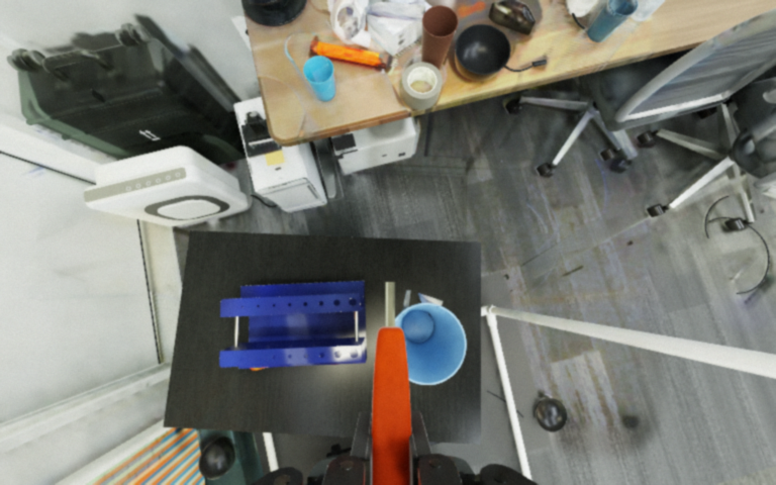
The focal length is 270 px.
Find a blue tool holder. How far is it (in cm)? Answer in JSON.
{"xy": [307, 337], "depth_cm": 44.3}
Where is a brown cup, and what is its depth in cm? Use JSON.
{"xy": [433, 42], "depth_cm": 68.0}
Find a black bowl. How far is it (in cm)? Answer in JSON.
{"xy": [487, 40], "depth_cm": 77.5}
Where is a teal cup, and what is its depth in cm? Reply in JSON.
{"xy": [606, 18], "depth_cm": 73.9}
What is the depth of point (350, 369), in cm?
43.8
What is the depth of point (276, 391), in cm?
43.4
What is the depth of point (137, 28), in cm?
88.7
